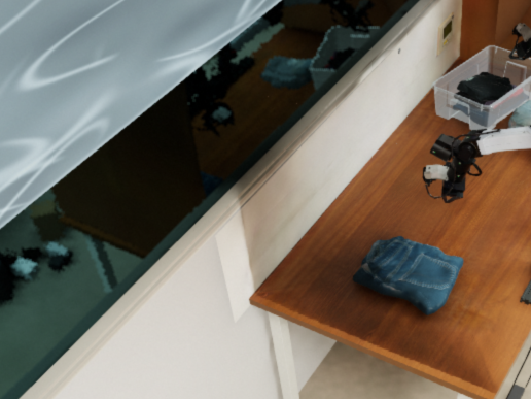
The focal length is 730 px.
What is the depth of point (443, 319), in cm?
219.4
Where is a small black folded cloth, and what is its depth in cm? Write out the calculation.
Pixel: (492, 90)
Edge pixels: (459, 90), (510, 84)
Size in pixels = √((510 - 459)² + (90 - 84)²) = 51 px
True size ≈ 19.6 cm
Distance from the camera = focal length × true size / size in pixels = 730 × 19.6 / 51 = 280.5 cm
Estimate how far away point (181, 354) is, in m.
2.150
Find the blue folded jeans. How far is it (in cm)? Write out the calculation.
Pixel: (430, 292)
Edge pixels: (368, 251), (451, 289)
Size in pixels = √((451 - 368)² + (289 - 251)²) = 91 px
True size ≈ 30.1 cm
Distance from the camera = focal length × true size / size in pixels = 730 × 30.1 / 91 = 241.5 cm
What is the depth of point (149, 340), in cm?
199.4
